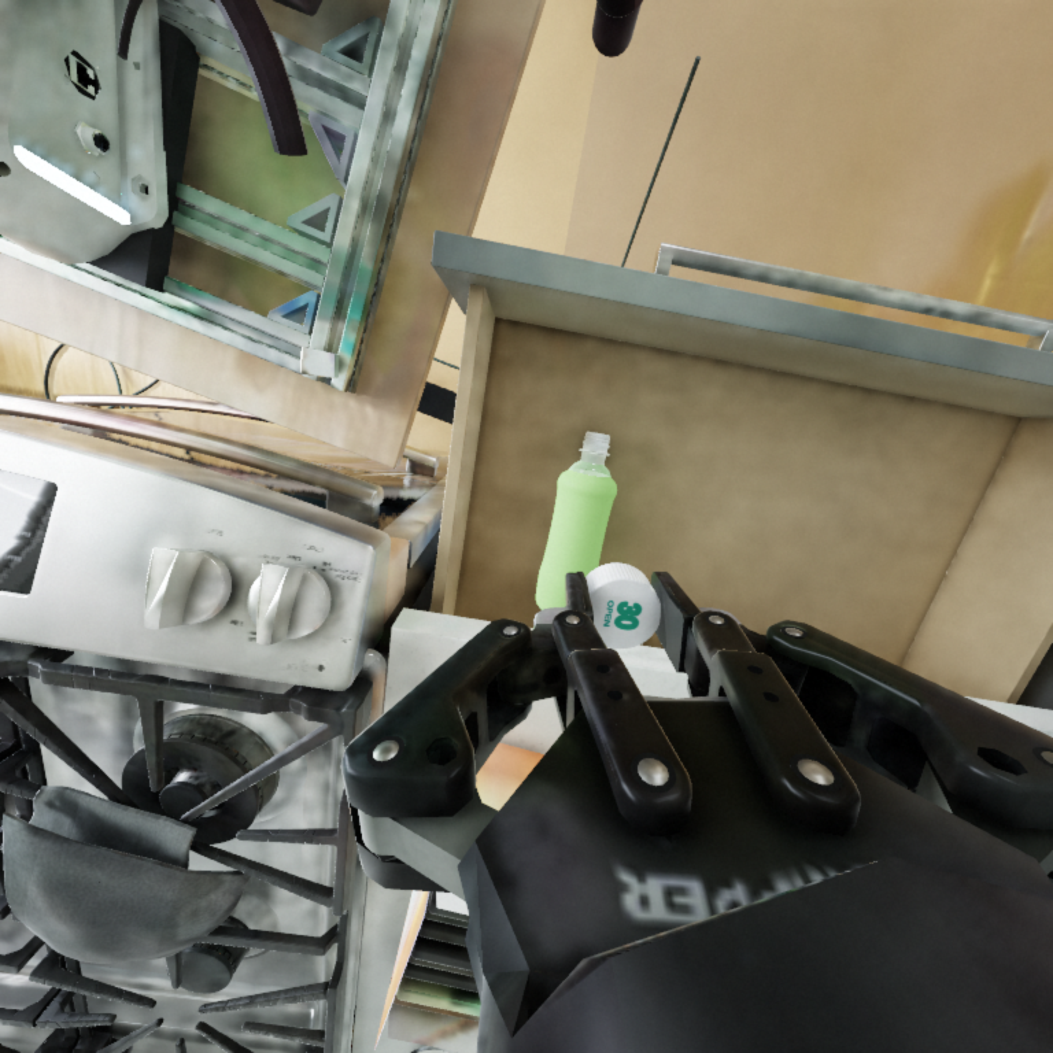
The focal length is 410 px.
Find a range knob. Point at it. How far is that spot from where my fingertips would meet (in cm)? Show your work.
Where the fingertips would meet: pixel (615, 595), depth ~ 16.7 cm
Range knob: pixel (198, 586), depth ~ 28.3 cm
Forward = object depth - fingertip depth = 28.3 - 16.7 = 11.6 cm
Right of the fingertips ~ -26.3 cm
Down from the fingertips ~ 1.3 cm
Total distance = sqrt(forward**2 + right**2 + down**2) = sqrt(11.6**2 + (-26.3)**2 + 1.3**2) = 28.8 cm
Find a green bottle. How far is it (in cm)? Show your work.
Position in the image: (564, 549)
Opposite edges: (552, 517), (605, 528)
Size in pixels = sqrt((605 - 552)**2 + (528 - 517)**2) = 54 px
Real size ~ 5.8 cm
Distance from the camera = focal length * real size / size in pixels = 410 * 5.8 / 54 = 44.0 cm
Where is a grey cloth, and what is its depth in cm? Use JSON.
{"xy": [140, 890], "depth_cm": 30.9}
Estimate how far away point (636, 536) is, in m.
0.497
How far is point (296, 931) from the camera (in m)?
0.459
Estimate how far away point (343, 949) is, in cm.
37.6
